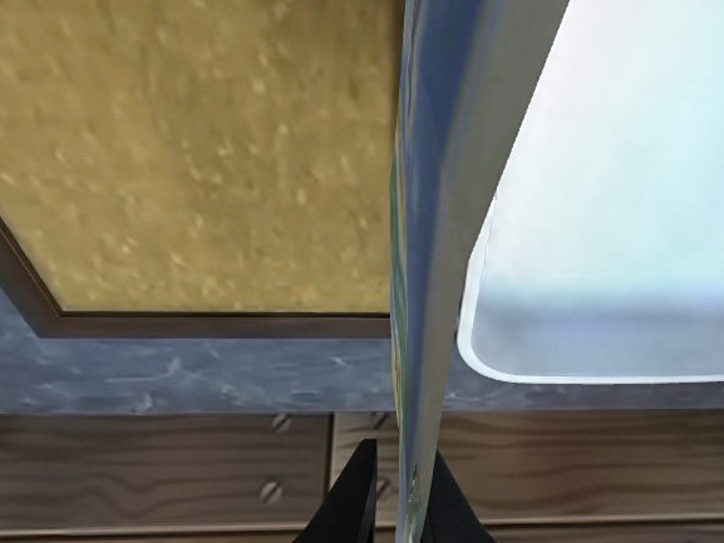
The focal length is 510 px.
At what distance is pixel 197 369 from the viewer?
44.9cm

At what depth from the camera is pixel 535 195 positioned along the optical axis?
0.30 meters

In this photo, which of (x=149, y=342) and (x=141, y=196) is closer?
(x=141, y=196)

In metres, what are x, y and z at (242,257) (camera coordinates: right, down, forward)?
(-0.075, -0.009, 0.333)

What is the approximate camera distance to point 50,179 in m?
0.30

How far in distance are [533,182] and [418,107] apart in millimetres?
247

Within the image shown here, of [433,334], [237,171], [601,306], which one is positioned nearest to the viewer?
[433,334]

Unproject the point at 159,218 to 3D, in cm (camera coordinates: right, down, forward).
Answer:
(-11.7, -3.1, 31.3)

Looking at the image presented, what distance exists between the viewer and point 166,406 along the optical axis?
49.3 centimetres

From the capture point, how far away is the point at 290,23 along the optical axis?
231 mm

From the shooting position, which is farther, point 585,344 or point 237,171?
point 585,344

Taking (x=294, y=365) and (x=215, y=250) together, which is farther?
(x=294, y=365)

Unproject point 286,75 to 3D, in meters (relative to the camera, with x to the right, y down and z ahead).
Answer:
(-0.035, -0.093, 0.248)

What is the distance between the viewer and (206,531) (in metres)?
0.43

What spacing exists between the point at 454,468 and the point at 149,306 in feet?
0.96

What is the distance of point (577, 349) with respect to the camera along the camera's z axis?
335 mm

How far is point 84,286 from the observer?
356 mm

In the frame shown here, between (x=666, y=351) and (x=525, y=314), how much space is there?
9.9 centimetres

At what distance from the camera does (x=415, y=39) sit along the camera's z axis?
68 millimetres

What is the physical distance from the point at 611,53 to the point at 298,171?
0.17 meters

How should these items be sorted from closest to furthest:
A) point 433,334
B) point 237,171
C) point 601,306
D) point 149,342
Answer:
point 433,334, point 237,171, point 601,306, point 149,342

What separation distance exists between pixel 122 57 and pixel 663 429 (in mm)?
531

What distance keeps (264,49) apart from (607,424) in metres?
0.45
